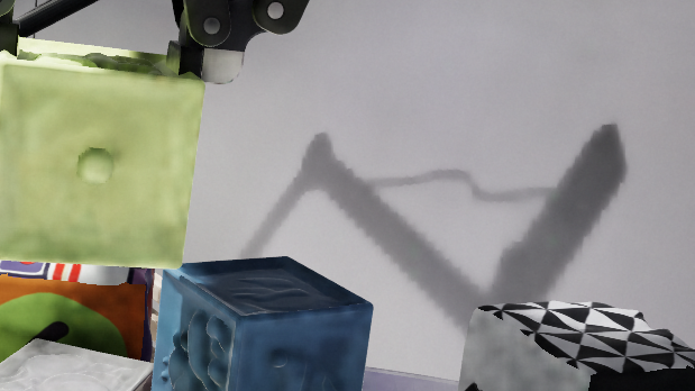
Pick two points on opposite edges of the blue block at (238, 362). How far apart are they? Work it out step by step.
True size ~ 7.5 cm
Opposite edges: (155, 354), (363, 374)
Size in pixels = sqrt((363 - 155)**2 + (374 - 354)**2) = 209 px
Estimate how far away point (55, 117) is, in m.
0.236
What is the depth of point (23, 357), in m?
0.358
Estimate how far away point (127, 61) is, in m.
0.271
